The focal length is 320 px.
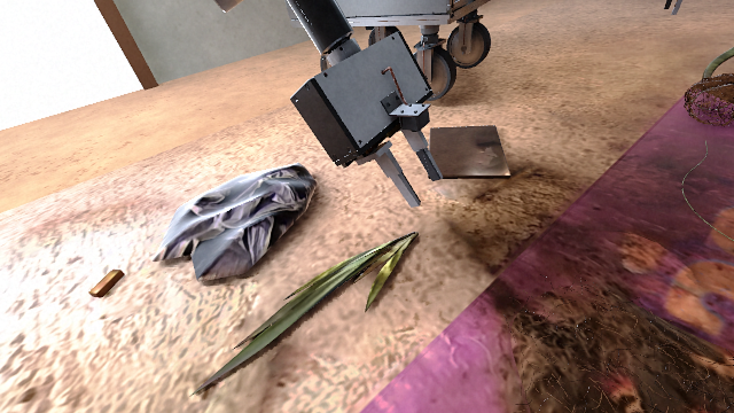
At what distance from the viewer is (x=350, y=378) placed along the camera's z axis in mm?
390

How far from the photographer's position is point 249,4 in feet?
5.825

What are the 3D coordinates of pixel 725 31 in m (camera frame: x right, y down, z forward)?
(1.339, -0.653, 1.177)

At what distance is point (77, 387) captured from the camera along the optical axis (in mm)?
427

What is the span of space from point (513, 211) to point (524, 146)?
24.8cm

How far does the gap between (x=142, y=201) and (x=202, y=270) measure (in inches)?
15.10

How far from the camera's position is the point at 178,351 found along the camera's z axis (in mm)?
449

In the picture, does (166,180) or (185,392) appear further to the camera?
(166,180)

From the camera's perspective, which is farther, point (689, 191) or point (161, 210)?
point (161, 210)

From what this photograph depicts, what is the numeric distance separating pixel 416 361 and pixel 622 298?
0.950ft

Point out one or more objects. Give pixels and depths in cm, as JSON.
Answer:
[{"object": "small yellow brown block", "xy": [114, 274], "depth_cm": 56.6}, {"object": "green leafy plant cutting", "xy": [321, 288], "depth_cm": 49.2}, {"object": "dark brown board", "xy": [463, 145], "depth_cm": 76.5}, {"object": "dark grey plastic bag", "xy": [273, 204], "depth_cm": 60.4}]

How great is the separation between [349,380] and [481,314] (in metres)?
0.195

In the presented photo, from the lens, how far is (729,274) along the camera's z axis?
0.430 meters

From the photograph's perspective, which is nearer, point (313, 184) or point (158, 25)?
point (313, 184)

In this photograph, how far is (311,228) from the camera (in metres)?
0.616

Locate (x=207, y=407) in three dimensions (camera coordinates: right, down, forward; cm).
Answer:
(-19.6, 24.6, 38.5)

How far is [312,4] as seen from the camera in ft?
0.997

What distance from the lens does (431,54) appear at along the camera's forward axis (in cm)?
87.3
